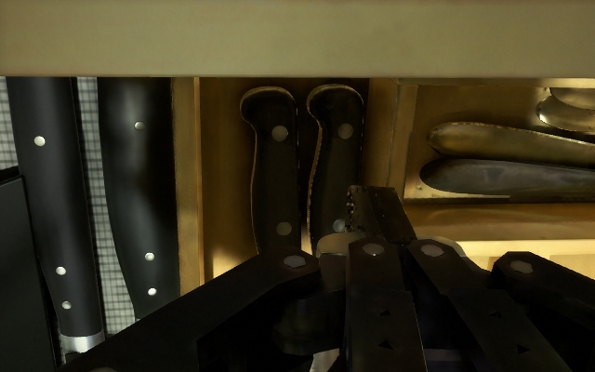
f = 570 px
The steak knife at (266,121) is at a depth of 0.210m.
The distance between the lens and the spot at pixel (139,214) is 0.221m.
As far as I can tell, the utensil at (514,171) is 0.221m from the camera.
